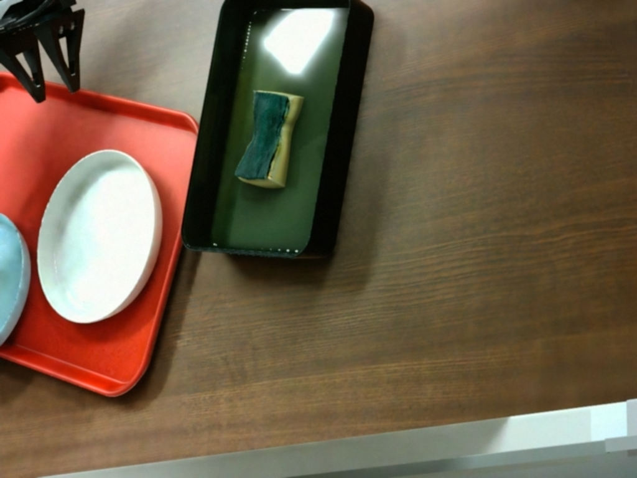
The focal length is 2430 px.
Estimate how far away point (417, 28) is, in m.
2.31
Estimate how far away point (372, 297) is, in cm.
228.1
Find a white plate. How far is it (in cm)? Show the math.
Position in the image: (101, 269)
Edge pixels: (76, 322), (124, 153)
Span in pixels = sqrt((124 - 76)**2 + (322 - 153)**2) = 176 px
Real span ~ 18.4 cm
Depth = focal length * real span / span in pixels = 2430 * 18.4 / 176 = 254.0 cm
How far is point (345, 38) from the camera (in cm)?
231.0
